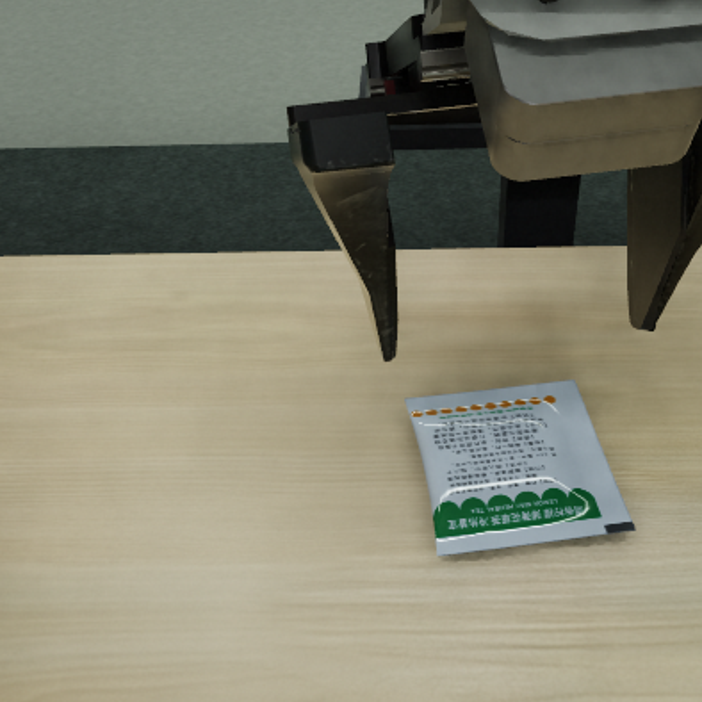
Q1. Please compute the straight-line distance between the sachet at (x=558, y=464) and pixel (x=54, y=403).
[A] 13.5cm
[B] 20.5cm
A1. B

Q2. What's the distance from my viewpoint to the sachet at (x=558, y=464)?
[A] 22.9cm
[B] 34.6cm
[C] 15.1cm
A2. B

Q3. In this image, which is closer: pixel (x=54, y=403) or pixel (x=38, y=150)?
[A] pixel (x=54, y=403)
[B] pixel (x=38, y=150)
A3. A

Q4. Looking at this photo, what's the depth of pixel (x=129, y=136)?
[A] 109.9cm
[B] 202.3cm
[C] 32.5cm
[D] 59.8cm
A4. B

Q5. Depth of pixel (x=134, y=152) from the viewer?
[A] 49.4cm
[B] 196.2cm
[C] 98.4cm
A5. B

Q6. Quick one: depth of pixel (x=389, y=478)?
[A] 59.8cm
[B] 35.8cm
A6. B

Q7. distance from camera to pixel (x=65, y=122)?
[A] 1164.6cm
[B] 656.5cm
[C] 370.1cm
[D] 208.6cm
A7. D

Q8. Pixel (x=569, y=154) is how far from pixel (x=129, y=136)?
[A] 103.0cm
[B] 193.9cm
A8. B

